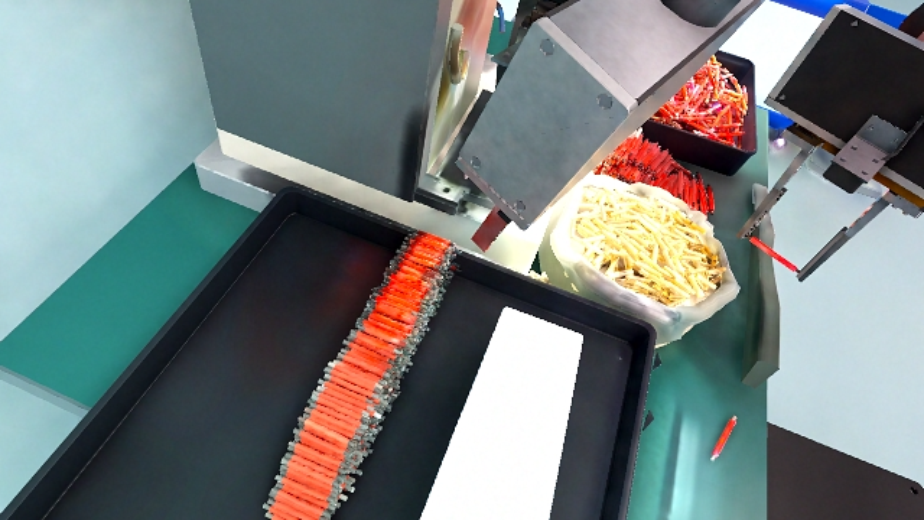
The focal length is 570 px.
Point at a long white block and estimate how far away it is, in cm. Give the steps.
Location: (523, 455)
Endpoints: (462, 411), (561, 450)
Apparent size = √((561 - 462)² + (450 - 411)²) = 106 px
True size ≈ 6.7 cm
Distance from the camera = focal length × true size / apparent size = 570 × 6.7 / 106 = 36.0 cm
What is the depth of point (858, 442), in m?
1.368
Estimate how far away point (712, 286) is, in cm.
49.3
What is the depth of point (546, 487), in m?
0.340
